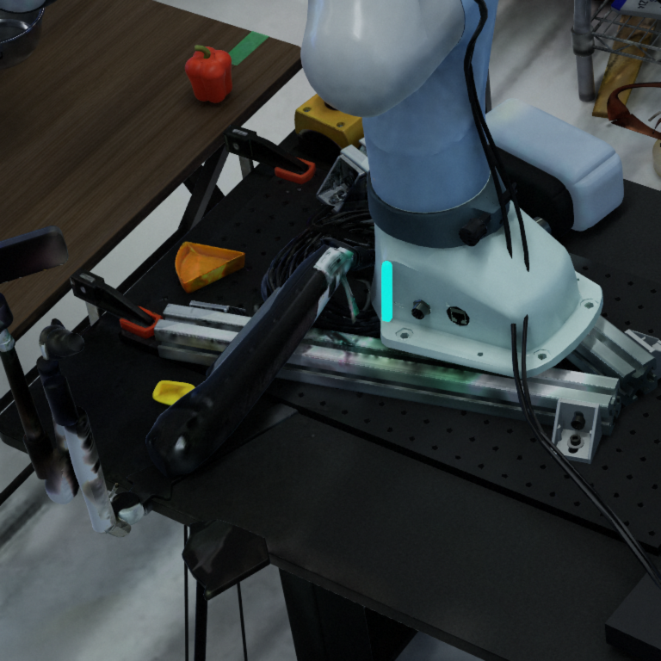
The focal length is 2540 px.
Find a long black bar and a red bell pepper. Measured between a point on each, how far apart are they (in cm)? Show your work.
Long black bar: at (192, 421), depth ≈ 236.4 cm
Red bell pepper: at (211, 76), depth ≈ 277.0 cm
Difference in the image plane ≈ 36.2 cm
Depth difference = 277.0 − 236.4 = 40.6 cm
Straight-line distance = √(difference in the image plane² + depth difference²) = √(36.2² + 40.6²) = 54.4 cm
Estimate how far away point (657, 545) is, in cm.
223.4
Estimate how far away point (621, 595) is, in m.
2.21
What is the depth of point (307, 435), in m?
2.40
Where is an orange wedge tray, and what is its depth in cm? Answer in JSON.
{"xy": [207, 269], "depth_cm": 257.2}
